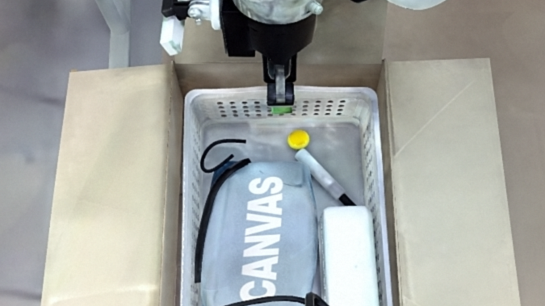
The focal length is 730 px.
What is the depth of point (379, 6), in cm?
79.5
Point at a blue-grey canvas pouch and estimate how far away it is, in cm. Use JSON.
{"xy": [243, 237], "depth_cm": 76.5}
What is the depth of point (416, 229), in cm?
76.2
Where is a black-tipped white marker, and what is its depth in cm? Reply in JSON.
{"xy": [305, 157], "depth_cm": 83.8}
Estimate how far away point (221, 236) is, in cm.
77.0
